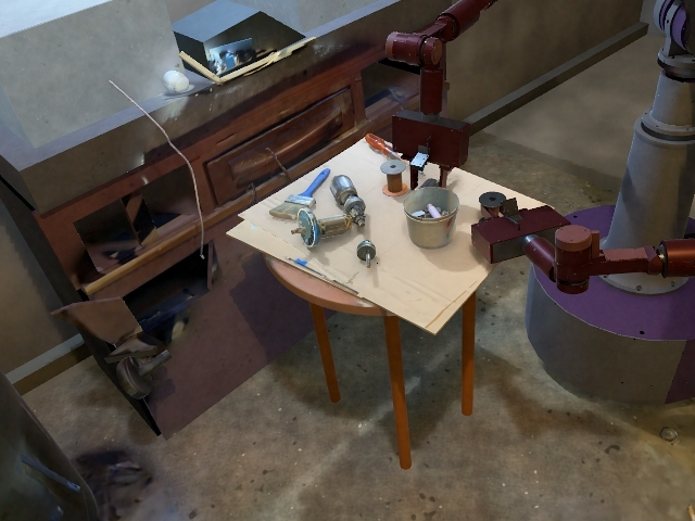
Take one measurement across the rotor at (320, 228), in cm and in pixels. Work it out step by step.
Real size ≈ 10.2 cm
Edges: (297, 225), (344, 233)
Size in the image = √((344 - 297)² + (233 - 225)²) = 48 px
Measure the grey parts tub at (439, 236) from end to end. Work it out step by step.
Real size ≈ 13.5 cm
Edges: (431, 186), (431, 249)
Size in the image = 249 - 186 = 63 px
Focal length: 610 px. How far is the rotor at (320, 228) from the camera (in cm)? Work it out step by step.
Depth = focal length × real size / size in the image = 610 × 10.2 / 48 = 129.6 cm
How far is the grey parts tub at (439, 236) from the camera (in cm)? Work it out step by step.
Depth = focal length × real size / size in the image = 610 × 13.5 / 63 = 130.7 cm
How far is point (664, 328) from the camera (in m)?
1.470
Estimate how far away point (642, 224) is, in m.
1.477
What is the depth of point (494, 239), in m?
1.104
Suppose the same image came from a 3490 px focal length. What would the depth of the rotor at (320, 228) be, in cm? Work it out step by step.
Depth = focal length × real size / size in the image = 3490 × 10.2 / 48 = 741.6 cm
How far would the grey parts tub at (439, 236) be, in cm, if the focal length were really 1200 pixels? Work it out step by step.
Depth = focal length × real size / size in the image = 1200 × 13.5 / 63 = 257.1 cm
